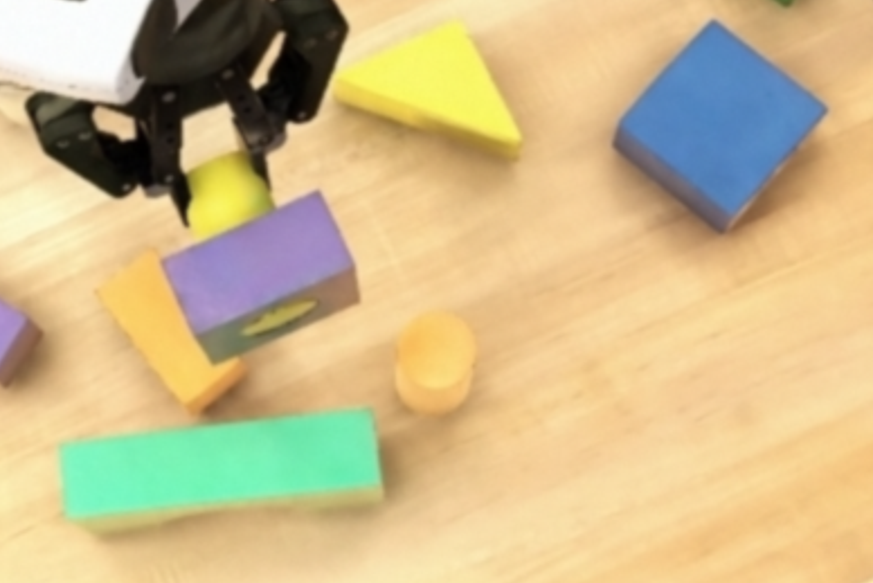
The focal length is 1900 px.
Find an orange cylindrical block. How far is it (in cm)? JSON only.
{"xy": [451, 347], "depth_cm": 90.2}
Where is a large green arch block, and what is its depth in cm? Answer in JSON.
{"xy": [192, 471], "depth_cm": 90.2}
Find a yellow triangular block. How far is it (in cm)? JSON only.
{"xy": [412, 73], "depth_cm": 97.5}
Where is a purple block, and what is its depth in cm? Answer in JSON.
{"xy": [246, 277], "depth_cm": 80.4}
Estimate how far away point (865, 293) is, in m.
0.97
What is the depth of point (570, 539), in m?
0.95
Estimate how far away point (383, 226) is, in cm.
99.8
